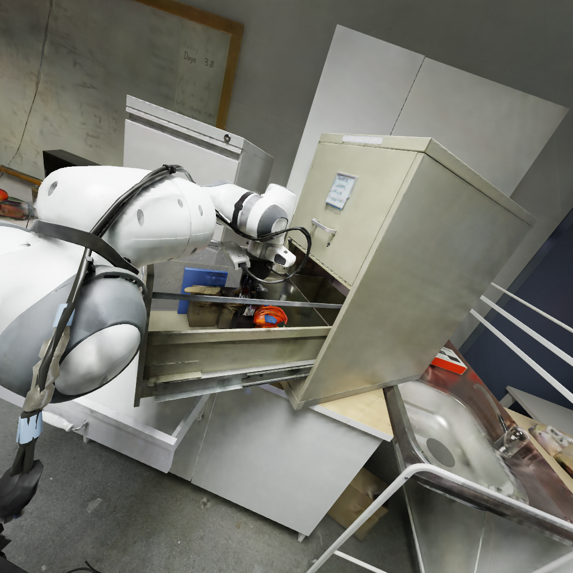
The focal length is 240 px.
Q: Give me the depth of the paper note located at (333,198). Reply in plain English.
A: Looks like 0.654 meters.
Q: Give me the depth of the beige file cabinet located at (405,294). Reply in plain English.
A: Looks like 0.685 meters.
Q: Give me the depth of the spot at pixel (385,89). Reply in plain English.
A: Looks like 1.015 meters.
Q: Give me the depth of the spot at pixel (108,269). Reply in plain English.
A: Looks like 0.204 meters.
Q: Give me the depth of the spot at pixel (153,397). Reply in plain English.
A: Looks like 0.783 meters.
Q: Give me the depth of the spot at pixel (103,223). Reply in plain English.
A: Looks like 0.199 meters.
